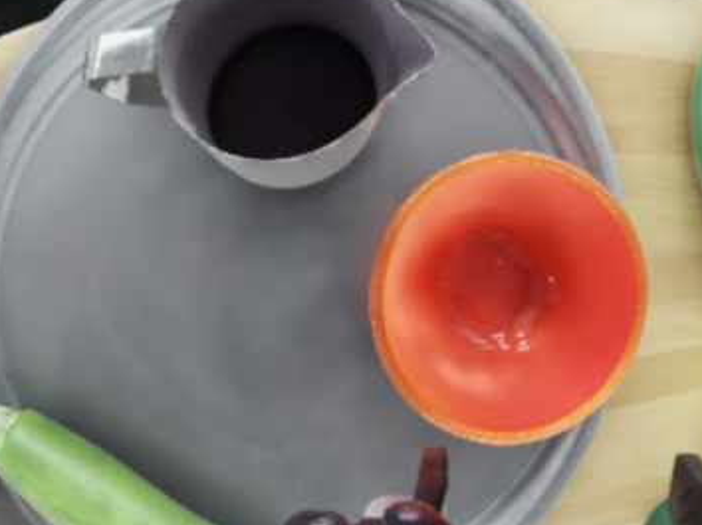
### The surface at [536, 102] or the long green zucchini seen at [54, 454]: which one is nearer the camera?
the long green zucchini seen at [54, 454]

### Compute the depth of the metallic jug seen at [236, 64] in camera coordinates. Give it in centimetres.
about 23 cm

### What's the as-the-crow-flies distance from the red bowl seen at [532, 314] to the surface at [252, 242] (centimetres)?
about 13 cm

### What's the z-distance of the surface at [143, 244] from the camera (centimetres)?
about 23 cm

